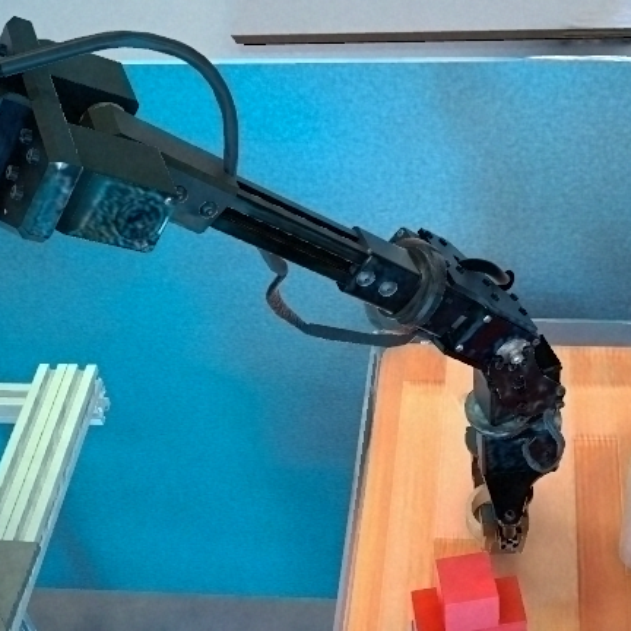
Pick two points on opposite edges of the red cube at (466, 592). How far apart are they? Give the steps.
Real span: about 3.1 cm
Endpoints: (438, 597), (496, 588)
Apparent span = sqrt((496 - 438)^2 + (597 - 588)^2) = 59 px
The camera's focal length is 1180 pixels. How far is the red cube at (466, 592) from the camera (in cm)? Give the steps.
Depth = focal length * real span / apparent span = 1180 * 3.1 / 59 = 62.0 cm
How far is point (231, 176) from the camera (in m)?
0.503
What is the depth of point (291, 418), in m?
1.076
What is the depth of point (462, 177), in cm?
86.1
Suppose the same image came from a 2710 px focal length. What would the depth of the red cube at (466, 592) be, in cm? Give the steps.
Depth = focal length * real span / apparent span = 2710 * 3.1 / 59 = 142.4 cm
